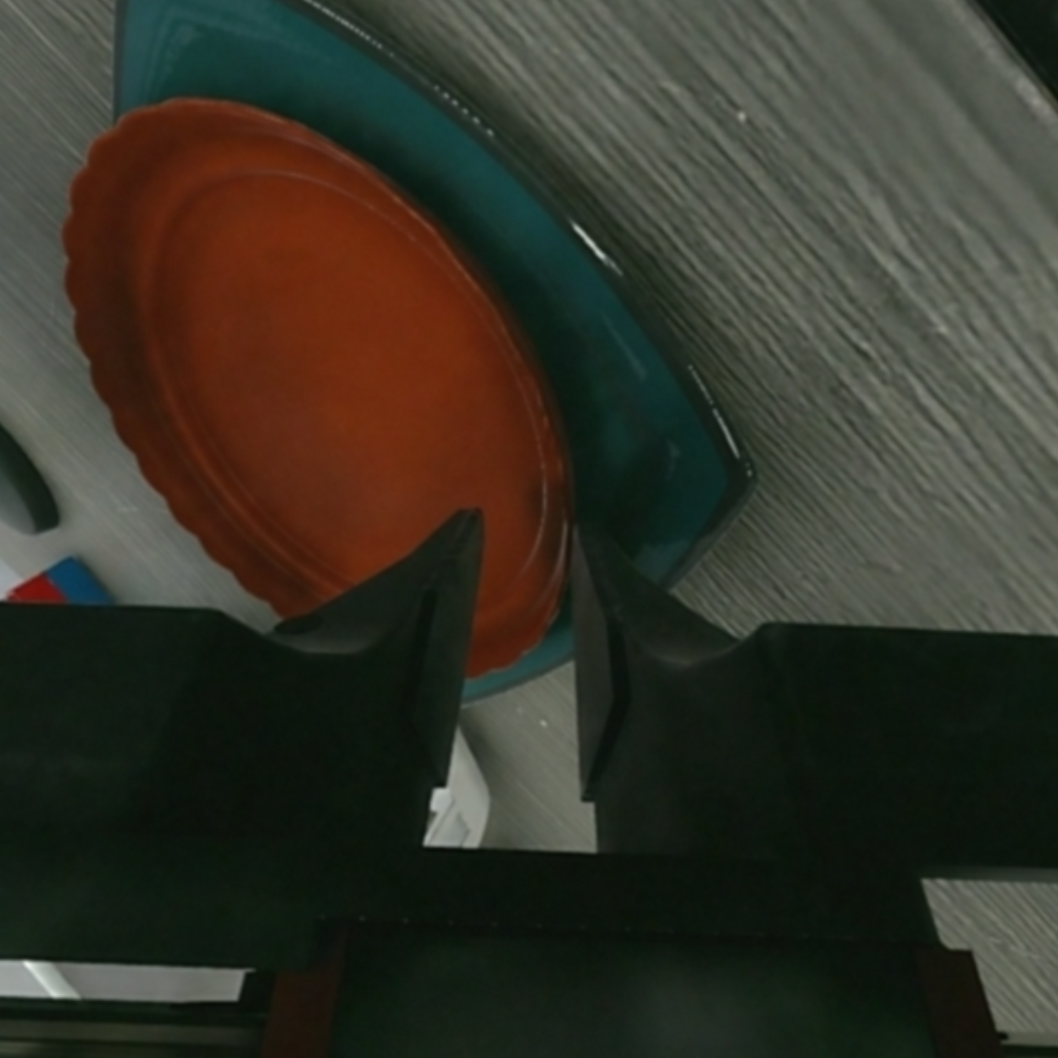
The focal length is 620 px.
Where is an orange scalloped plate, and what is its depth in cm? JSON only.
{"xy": [353, 429], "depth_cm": 19.2}
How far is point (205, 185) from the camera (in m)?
0.159
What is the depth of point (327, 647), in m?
0.068
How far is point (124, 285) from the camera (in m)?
0.190
